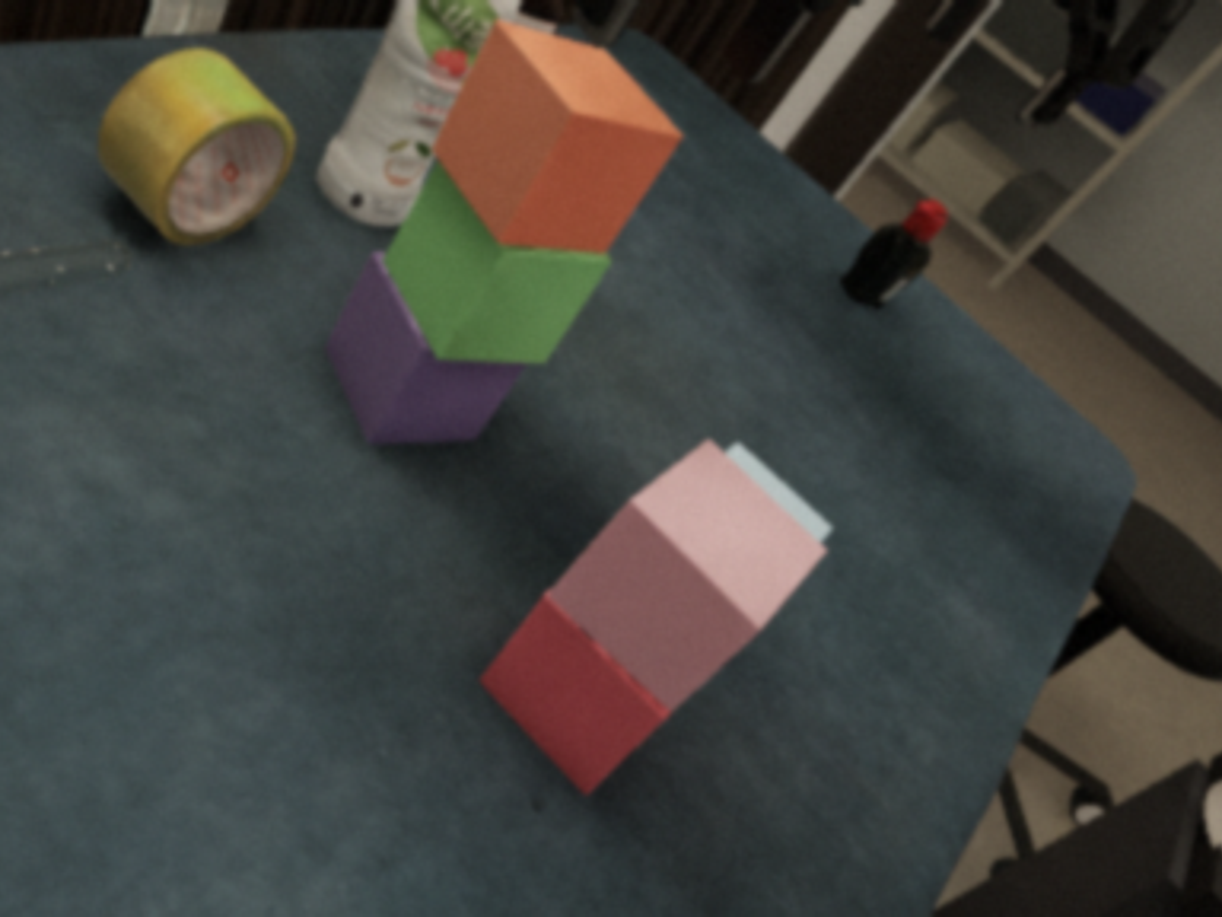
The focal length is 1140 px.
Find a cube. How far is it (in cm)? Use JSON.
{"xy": [545, 695], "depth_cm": 49.6}
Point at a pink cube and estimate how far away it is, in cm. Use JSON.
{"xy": [688, 558], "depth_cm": 42.6}
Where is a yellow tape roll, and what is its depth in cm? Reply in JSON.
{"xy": [211, 157], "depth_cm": 65.3}
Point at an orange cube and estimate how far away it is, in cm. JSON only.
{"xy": [574, 157], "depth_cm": 48.5}
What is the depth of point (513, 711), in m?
0.511
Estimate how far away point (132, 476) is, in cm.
50.4
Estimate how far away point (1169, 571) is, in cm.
159.3
